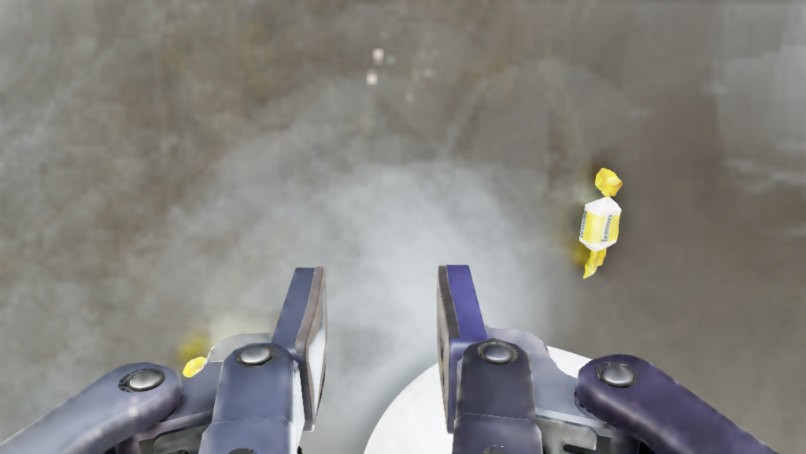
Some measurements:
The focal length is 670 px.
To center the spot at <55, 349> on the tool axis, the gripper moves 12 cm left and 5 cm down.
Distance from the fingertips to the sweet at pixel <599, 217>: 17 cm.
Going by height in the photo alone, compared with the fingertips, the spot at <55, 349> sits lower.
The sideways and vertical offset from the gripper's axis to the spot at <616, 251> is 11 cm right and 6 cm down.
